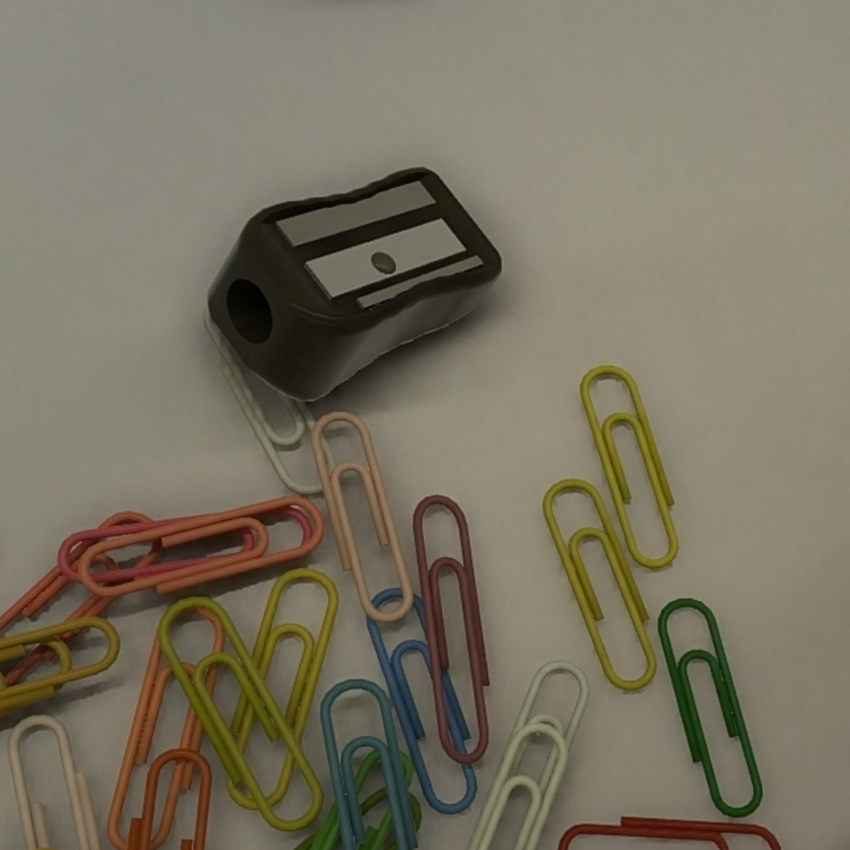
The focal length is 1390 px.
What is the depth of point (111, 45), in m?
0.192
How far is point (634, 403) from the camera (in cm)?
19.0
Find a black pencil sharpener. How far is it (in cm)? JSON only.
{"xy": [340, 277], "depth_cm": 16.7}
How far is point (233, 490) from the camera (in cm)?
17.3
